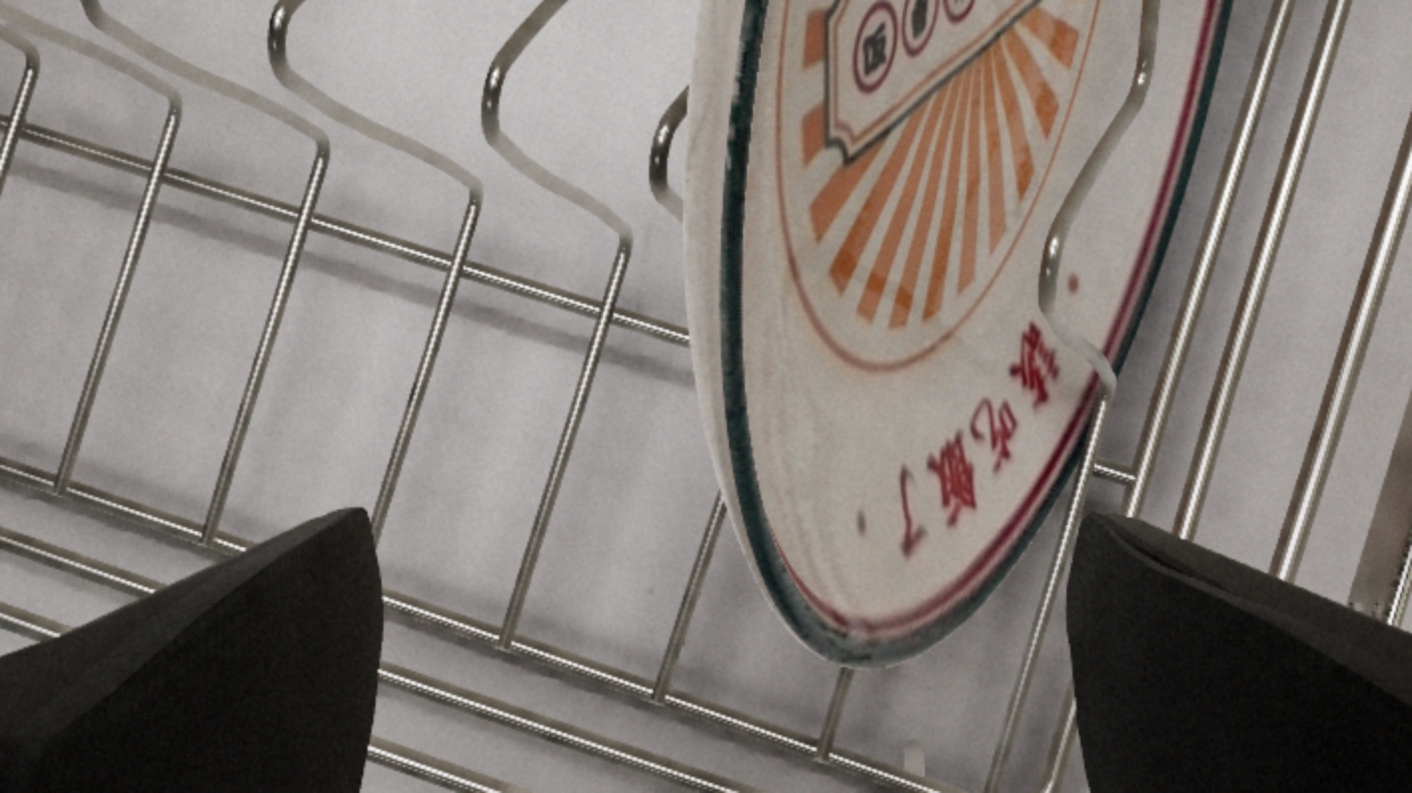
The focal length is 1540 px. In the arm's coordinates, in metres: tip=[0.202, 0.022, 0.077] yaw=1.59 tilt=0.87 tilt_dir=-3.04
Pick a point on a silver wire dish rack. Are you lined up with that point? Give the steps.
Silver wire dish rack: pixel (608, 310)
Spot straight below the gripper: (731, 457)
Offset right in the image ≈ -0.031 m
Offset up in the image ≈ 0.025 m
Image right, in the arm's axes = (cos(yaw), sin(yaw)) = (cos(1.59), sin(1.59)) = (-0.019, 1.000)
Image up, in the arm's axes = (-sin(yaw), cos(yaw)) = (-1.000, -0.019)
Move = offset right · image right + offset up · image up = -0.031 · (-0.019, 1.000) + 0.025 · (-1.000, -0.019) = (-0.024, -0.031) m
Goal = tip + move = (0.202, 0.022) + (-0.024, -0.031) = (0.178, -0.009) m
Distance to move = √((-0.024)² + (-0.031)²) = 0.039 m
Lined up (within 0.02 m)? 0.039 ≥ 0.02, so no
